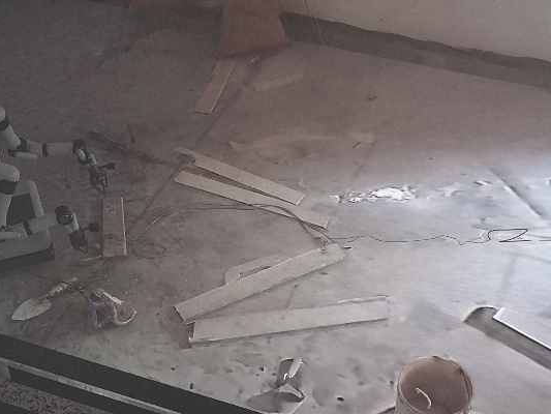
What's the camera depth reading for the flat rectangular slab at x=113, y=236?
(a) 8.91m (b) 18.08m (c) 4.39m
(c)
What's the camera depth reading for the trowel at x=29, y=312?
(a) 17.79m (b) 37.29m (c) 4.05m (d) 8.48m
(c)
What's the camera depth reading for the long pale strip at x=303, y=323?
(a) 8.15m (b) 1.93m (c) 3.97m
(c)
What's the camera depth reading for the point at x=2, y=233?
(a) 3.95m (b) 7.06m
(a)
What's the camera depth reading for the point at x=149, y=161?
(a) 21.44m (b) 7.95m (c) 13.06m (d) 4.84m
(d)
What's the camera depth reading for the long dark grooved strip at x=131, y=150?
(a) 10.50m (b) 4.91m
(b)
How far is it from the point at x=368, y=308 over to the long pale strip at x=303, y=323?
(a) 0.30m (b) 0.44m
(a)
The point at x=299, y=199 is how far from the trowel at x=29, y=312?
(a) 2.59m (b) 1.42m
(b)
